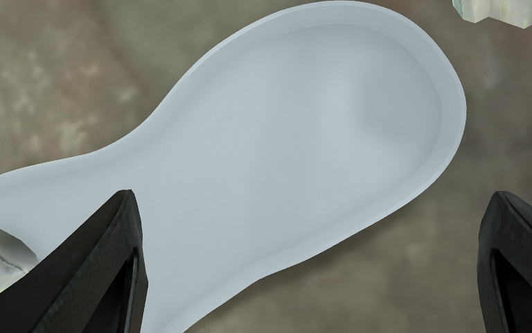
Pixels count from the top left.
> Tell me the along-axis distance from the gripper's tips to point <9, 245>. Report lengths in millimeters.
Looks like 71 mm.
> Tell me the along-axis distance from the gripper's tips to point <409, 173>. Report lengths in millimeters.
Looks like 87 mm.
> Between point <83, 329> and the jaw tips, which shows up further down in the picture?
Point <83, 329> is further down in the picture.
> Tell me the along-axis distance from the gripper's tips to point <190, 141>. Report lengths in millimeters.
Looks like 104 mm.
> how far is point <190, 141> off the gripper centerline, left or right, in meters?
Should be 0.044 m to the left.
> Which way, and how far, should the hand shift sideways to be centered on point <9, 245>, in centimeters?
Just about 12.4 cm to the left.
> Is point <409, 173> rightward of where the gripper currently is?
yes
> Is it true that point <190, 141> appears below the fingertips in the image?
No.
